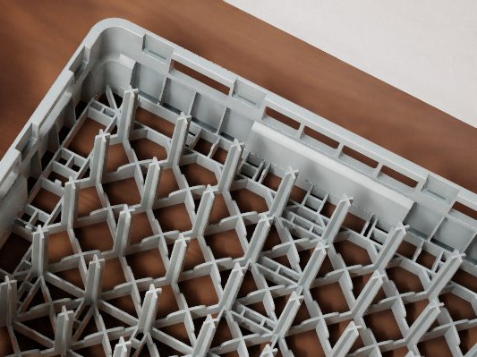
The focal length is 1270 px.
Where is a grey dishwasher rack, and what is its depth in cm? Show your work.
Pixel: (303, 159)
Opposite edges: (222, 67), (222, 353)
Size in pixels = 353 - 67 = 286 px
Physical size ≈ 25.2 cm
Distance = focal length · physical size / size in pixels = 1270 · 25.2 / 286 = 111.9 cm
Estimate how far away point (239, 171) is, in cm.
118.9
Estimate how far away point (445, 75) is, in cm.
122.3
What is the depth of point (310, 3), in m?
1.234
